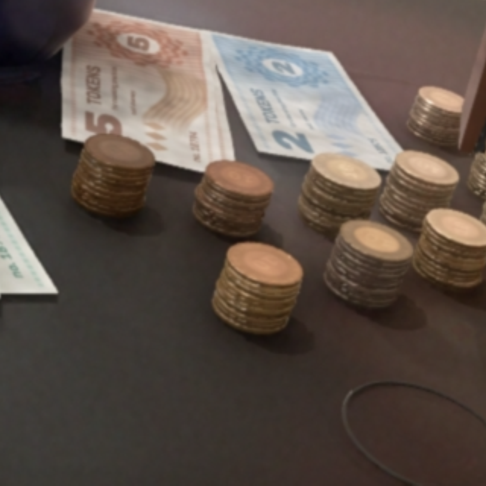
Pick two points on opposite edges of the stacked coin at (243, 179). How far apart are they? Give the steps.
Real size ≈ 2.7 cm
Endpoints: (205, 167), (273, 190)
Size in the image = √((273 - 205)² + (190 - 167)²) = 72 px
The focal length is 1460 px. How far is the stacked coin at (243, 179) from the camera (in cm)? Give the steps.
Distance from the camera = focal length · real size / size in the image = 1460 · 2.7 / 72 = 54.8 cm
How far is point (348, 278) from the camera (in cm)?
52.8
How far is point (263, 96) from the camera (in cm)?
68.1
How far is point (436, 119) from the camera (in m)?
0.698
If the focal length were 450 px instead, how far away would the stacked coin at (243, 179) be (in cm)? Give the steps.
Distance from the camera = focal length · real size / size in the image = 450 · 2.7 / 72 = 16.9 cm
